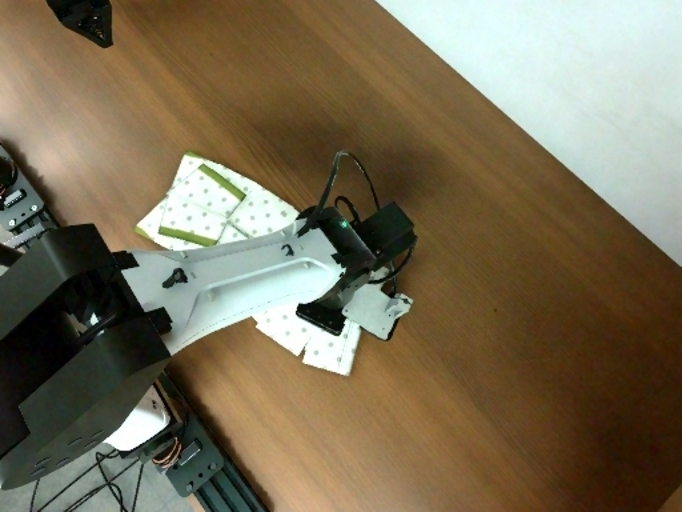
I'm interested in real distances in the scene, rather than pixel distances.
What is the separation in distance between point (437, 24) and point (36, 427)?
2.715 feet

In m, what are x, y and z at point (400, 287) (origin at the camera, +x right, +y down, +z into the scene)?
(0.095, 0.050, 0.674)

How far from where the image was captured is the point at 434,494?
0.583 metres

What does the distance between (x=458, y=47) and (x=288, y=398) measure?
0.676 metres

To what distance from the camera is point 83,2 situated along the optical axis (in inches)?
20.48

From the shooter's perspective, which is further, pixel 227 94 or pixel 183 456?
pixel 227 94

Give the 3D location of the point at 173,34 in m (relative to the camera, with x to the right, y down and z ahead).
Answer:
(-0.330, -0.437, 0.825)

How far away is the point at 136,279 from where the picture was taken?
232 millimetres

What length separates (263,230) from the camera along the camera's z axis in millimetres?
690

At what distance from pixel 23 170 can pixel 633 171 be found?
3.310 ft

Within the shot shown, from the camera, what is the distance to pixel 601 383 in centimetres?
63.2

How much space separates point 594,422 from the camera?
2.019 feet

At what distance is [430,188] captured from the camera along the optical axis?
2.392 ft

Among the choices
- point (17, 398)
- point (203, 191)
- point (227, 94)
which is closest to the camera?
point (17, 398)

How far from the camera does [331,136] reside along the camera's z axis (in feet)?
2.488

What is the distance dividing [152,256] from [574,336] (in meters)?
0.639

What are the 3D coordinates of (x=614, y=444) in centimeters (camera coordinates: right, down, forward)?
(39.7, 27.3, 60.6)

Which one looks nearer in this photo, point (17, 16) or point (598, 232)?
point (598, 232)

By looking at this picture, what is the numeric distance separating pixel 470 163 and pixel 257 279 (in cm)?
56.9

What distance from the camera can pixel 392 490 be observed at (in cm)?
58.3

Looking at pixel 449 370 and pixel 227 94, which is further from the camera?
pixel 227 94

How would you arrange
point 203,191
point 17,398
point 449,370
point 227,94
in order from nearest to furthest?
point 17,398, point 449,370, point 203,191, point 227,94

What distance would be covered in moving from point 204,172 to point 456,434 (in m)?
0.577
